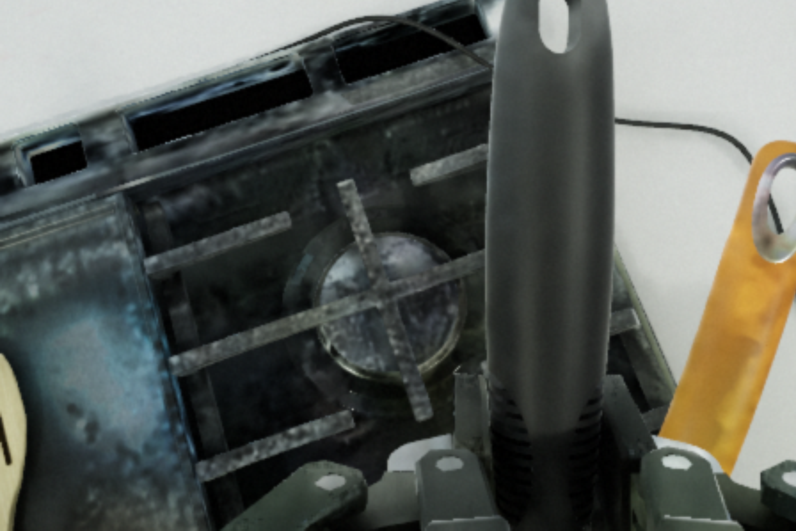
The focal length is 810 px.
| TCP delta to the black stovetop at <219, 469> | 144 mm left / 145 mm down / 221 mm forward |
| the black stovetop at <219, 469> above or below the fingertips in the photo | below |
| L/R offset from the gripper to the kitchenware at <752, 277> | 87 mm right |
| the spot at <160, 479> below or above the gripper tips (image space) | below |
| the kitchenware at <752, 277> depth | 287 mm |
